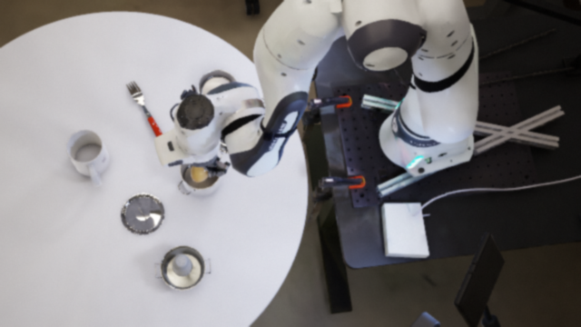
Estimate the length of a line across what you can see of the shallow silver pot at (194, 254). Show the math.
True size ≈ 10.3 cm
Edges: (167, 283), (199, 252)
Apparent size = sqrt((199 - 167)^2 + (283 - 252)^2) = 45 px
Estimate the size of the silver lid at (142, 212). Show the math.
True size ≈ 9.9 cm
Edges: (127, 229), (157, 198)
Apparent size = sqrt((157 - 127)^2 + (229 - 198)^2) = 43 px
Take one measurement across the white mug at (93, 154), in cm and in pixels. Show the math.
True size ≈ 8.2 cm
Edges: (75, 166), (105, 147)
Apparent size = sqrt((105 - 75)^2 + (166 - 147)^2) = 36 px
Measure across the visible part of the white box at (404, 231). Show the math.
True size ≈ 12.2 cm
Edges: (402, 203), (407, 257)
Apparent size = sqrt((407 - 402)^2 + (257 - 203)^2) = 54 px
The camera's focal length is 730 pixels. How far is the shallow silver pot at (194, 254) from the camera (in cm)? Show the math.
Distance = focal length * true size / apparent size = 730 * 10.3 / 45 = 167.1 cm
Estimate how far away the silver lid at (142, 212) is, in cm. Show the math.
Distance = focal length * true size / apparent size = 730 * 9.9 / 43 = 168.1 cm
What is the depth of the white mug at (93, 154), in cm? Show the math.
Distance = focal length * true size / apparent size = 730 * 8.2 / 36 = 166.3 cm
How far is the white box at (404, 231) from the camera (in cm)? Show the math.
Distance = focal length * true size / apparent size = 730 * 12.2 / 54 = 164.9 cm
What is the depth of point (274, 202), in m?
1.74
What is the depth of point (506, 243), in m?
1.72
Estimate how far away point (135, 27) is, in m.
1.85
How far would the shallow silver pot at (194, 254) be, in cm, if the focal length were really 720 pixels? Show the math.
Distance = focal length * true size / apparent size = 720 * 10.3 / 45 = 164.8 cm
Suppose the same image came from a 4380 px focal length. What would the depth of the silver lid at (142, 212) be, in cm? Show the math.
Distance = focal length * true size / apparent size = 4380 * 9.9 / 43 = 1008.4 cm
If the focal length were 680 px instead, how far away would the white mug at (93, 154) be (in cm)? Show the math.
Distance = focal length * true size / apparent size = 680 * 8.2 / 36 = 154.9 cm
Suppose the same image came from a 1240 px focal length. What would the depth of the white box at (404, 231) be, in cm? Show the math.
Distance = focal length * true size / apparent size = 1240 * 12.2 / 54 = 280.1 cm
